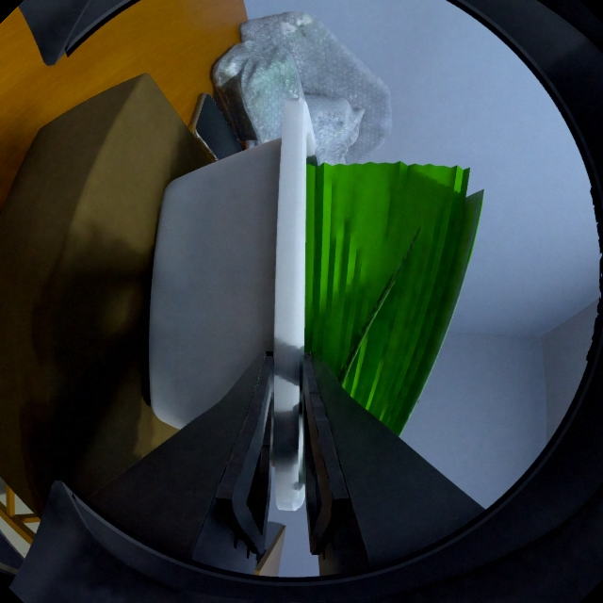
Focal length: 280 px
1. does the camera sit more than 20 mm from the spot at (239, 512)
[1] No
[2] Yes
[2]
2. What is the distance between the spot at (411, 153) and the spot at (166, 132), measured point to point?
[1] 1829 mm
[2] 856 mm
[3] 400 mm
[2]
3. Which one is more in the foreground, the spot at (57, 435) or the spot at (411, 153)?
[1] the spot at (411, 153)
[2] the spot at (57, 435)
[2]
4. Find out if the spot at (514, 251) is farther than 760 mm from the camera
[1] Yes
[2] No
[1]
5. Does the spot at (166, 132) fall at a range of less than 50 mm from the camera?
[1] Yes
[2] No
[2]
6. What's the distance from my viewpoint to the spot at (169, 254)?
[1] 228 mm
[2] 69 mm
[3] 125 mm
[3]
7. If you measured straight from the spot at (239, 512) to the spot at (48, 402) with a ruler, what would you get?
[1] 90 mm
[2] 46 mm
[1]
8. How far is the spot at (514, 251) away from the spot at (57, 435)?
[1] 1505 mm
[2] 777 mm
[3] 2914 mm
[1]
